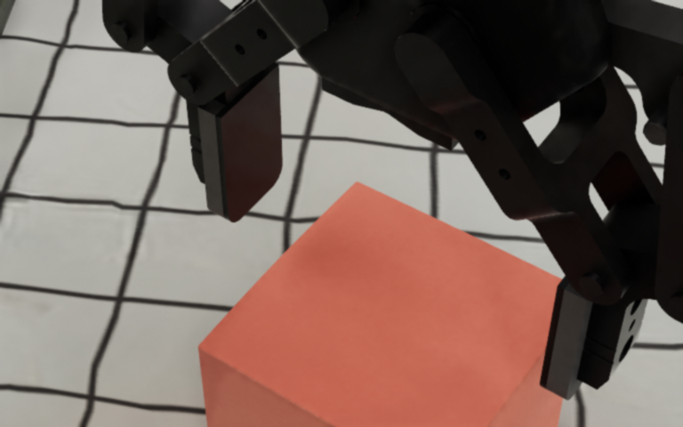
Query: What is the depth value of the spot at pixel x=628, y=28?
Result: 9.5 inches
Query: What is the depth value of the spot at pixel x=631, y=332?
Result: 11.8 inches
Query: What is the depth value of the spot at pixel x=274, y=341?
Result: 13.4 inches
Query: What is the depth value of the spot at pixel x=607, y=94?
Result: 10.8 inches
Query: What is the depth value of the spot at pixel x=619, y=5?
Result: 9.7 inches
